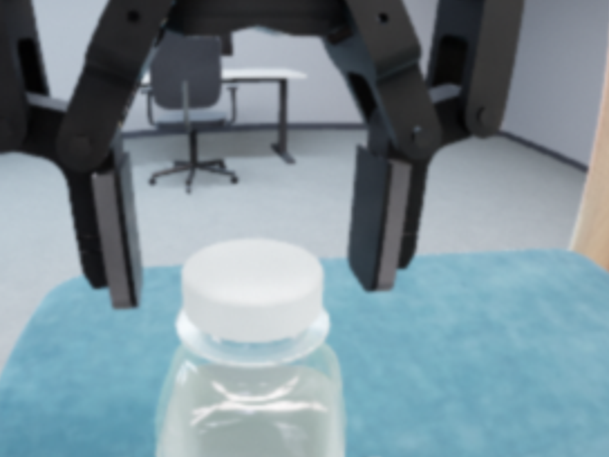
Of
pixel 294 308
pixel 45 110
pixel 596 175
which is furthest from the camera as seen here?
pixel 596 175

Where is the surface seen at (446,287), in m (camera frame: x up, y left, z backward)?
(-0.061, -0.155, -0.512)

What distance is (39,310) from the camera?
42.6cm

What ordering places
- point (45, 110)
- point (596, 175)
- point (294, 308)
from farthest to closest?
point (596, 175)
point (294, 308)
point (45, 110)

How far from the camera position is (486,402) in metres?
0.343

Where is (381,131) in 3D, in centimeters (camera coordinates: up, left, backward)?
(2.5, -2.0, -12.3)

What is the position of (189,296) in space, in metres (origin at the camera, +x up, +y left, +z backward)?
(-0.017, 0.029, -0.121)

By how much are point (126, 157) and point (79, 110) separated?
23 millimetres

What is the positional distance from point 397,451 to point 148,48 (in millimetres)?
290

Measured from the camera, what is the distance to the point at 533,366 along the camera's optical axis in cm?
38.7

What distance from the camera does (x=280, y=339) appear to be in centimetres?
11.9

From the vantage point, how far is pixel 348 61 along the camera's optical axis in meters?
0.117

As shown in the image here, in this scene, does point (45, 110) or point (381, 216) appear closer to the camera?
point (45, 110)

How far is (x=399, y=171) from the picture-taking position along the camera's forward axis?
4.66 inches

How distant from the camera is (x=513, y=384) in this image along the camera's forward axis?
36.4cm

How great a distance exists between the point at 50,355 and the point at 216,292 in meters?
0.326

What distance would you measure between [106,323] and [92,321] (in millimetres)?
15

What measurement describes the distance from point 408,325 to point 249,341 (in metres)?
0.346

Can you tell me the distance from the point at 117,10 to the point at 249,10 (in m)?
0.027

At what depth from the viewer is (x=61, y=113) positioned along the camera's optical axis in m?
0.098

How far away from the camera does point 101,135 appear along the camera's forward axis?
9.7cm

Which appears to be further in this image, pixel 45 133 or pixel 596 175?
pixel 596 175
